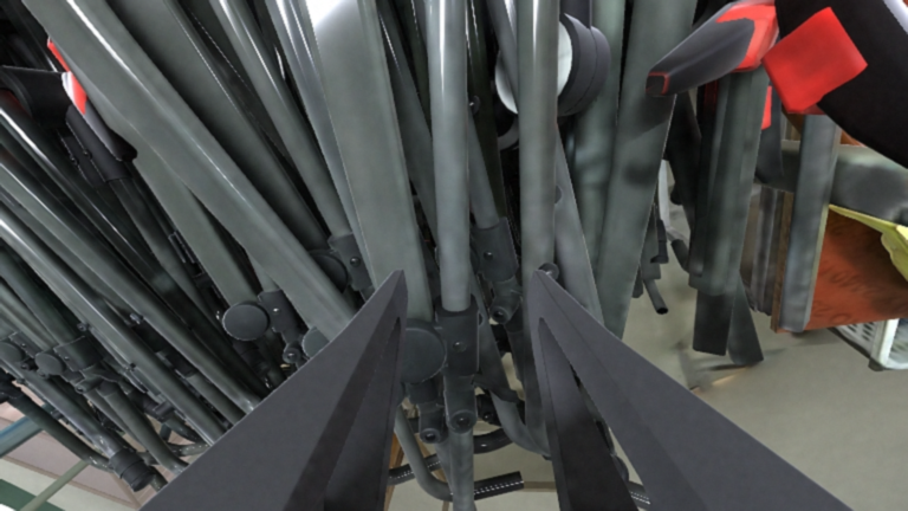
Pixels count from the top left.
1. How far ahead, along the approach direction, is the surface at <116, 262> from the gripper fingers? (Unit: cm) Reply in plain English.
The surface at <116, 262> lies ahead of the gripper tips, along the gripper axis, by 12.6 cm.
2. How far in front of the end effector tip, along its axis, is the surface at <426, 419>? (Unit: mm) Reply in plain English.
Along the gripper's pointing direction, the surface at <426, 419> lies ahead of the fingertips by 5 mm.
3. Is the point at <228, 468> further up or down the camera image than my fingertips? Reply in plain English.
The point at <228, 468> is further down in the camera image.
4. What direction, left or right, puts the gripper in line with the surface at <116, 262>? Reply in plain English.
Measured against the claw, the surface at <116, 262> lies left.
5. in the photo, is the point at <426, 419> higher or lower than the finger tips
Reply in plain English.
The point at <426, 419> is lower in the photo.
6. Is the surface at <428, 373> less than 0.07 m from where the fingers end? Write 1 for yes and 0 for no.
0
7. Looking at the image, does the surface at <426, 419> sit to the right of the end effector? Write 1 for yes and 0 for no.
0
